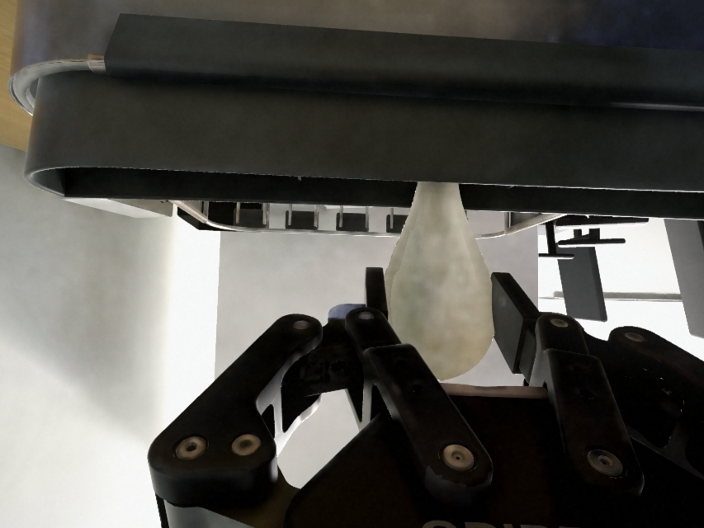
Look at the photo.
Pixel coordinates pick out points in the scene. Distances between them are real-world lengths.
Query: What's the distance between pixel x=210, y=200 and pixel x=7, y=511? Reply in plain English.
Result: Measured point to point, pixel x=210, y=200 and pixel x=7, y=511 are 30.1 inches apart.
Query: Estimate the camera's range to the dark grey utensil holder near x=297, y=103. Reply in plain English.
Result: The z-distance from the camera to the dark grey utensil holder near x=297, y=103 is 5.6 inches.
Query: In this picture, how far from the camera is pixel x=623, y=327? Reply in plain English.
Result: Pixel x=623, y=327 sits 4.8 inches from the camera.
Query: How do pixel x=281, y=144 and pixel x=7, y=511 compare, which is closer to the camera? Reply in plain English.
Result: Weighing pixel x=281, y=144 against pixel x=7, y=511 for camera distance, the nearer is pixel x=281, y=144.
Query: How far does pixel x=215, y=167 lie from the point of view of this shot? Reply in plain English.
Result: From where the picture was taken, pixel x=215, y=167 is about 5.4 inches away.
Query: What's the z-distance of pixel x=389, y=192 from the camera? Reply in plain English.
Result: The image puts pixel x=389, y=192 at a depth of 7.7 inches.
